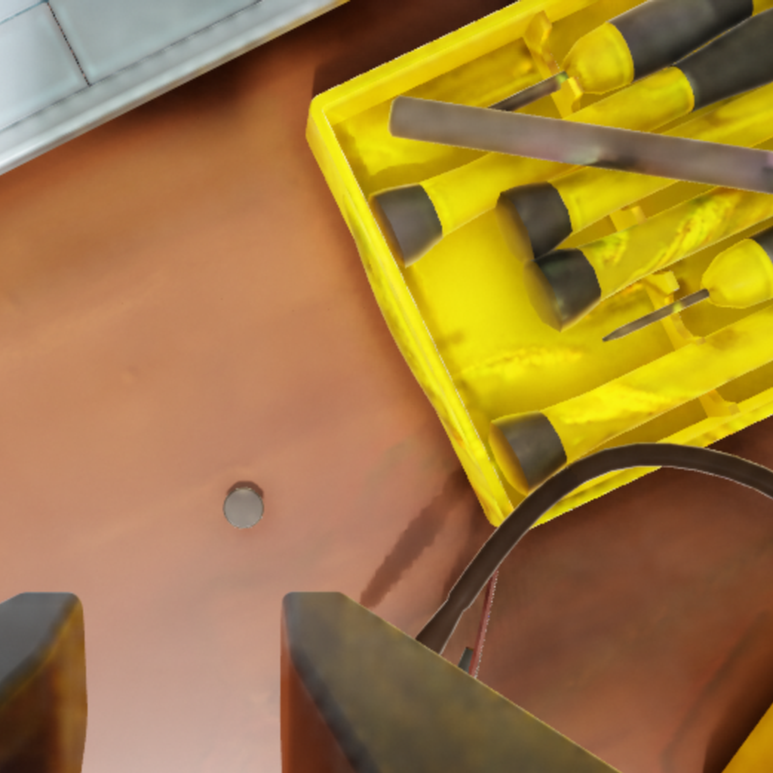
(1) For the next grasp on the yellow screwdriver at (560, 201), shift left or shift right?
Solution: That's right.
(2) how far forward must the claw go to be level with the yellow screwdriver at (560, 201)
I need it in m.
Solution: 0.120 metres.
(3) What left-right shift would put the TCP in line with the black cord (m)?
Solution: Roughly 0.045 metres right.
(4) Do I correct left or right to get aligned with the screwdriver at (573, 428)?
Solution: Right, judging by the image.
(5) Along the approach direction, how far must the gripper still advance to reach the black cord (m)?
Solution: 0.094 metres ahead.
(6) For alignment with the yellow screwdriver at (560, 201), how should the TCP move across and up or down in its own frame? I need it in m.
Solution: The alignment correction needed for the yellow screwdriver at (560, 201) in the end effector's frame is 0.055 metres right and 0.020 metres up.
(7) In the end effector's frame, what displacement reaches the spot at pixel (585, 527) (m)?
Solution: In gripper coordinates, the offset from the fingertips to the spot at pixel (585, 527) is 0.062 metres right, 0.035 metres down and 0.117 metres forward.
